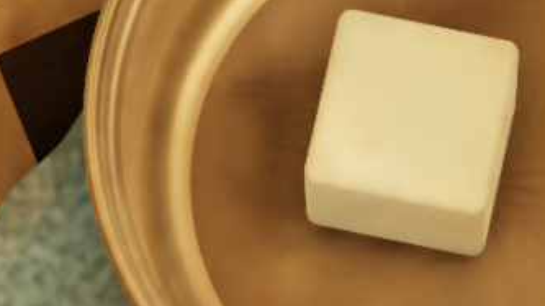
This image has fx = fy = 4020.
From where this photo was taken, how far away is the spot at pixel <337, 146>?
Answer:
0.525 meters
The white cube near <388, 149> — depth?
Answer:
0.524 meters
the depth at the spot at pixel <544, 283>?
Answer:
0.544 meters
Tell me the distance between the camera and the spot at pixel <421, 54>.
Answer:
0.528 meters
